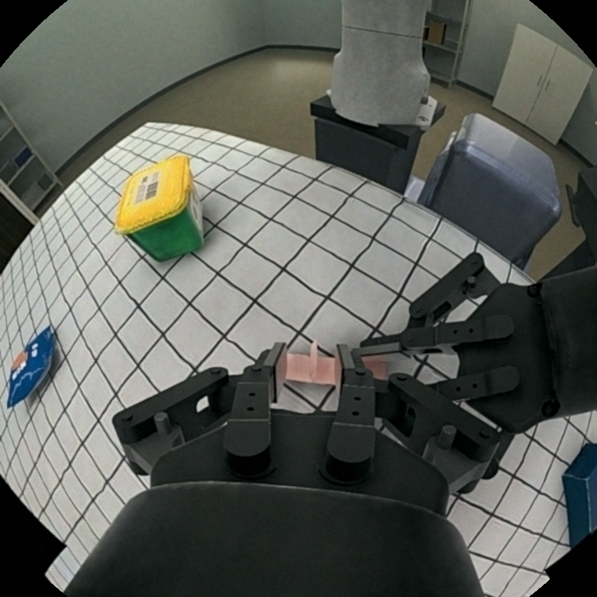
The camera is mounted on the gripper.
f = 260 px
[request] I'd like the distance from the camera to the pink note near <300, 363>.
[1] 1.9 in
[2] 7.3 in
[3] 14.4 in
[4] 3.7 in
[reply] 2
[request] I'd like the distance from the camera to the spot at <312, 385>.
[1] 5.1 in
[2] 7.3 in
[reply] 2
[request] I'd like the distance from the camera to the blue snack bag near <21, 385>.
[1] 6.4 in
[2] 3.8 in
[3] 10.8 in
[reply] 1
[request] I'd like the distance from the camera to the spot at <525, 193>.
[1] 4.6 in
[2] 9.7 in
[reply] 2
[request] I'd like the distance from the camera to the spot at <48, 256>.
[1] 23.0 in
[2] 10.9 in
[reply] 2
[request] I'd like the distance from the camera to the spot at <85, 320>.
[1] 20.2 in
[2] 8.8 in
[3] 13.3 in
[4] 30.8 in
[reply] 2
